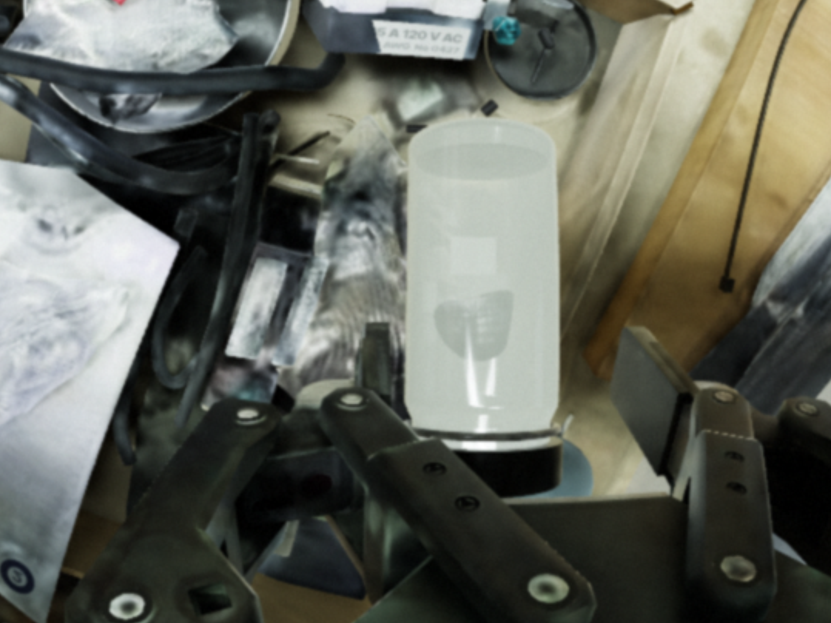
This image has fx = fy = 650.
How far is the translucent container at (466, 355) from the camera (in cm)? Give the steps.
Physical size ≈ 9.0 cm
Opposite edges: (482, 117), (482, 448)
Size in pixels = 448 − 117 = 331 px
Depth = focal length × physical size / size in pixels = 650 × 9.0 / 331 = 17.7 cm
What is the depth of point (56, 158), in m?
0.214
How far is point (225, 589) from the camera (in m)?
0.071
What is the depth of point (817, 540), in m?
0.105
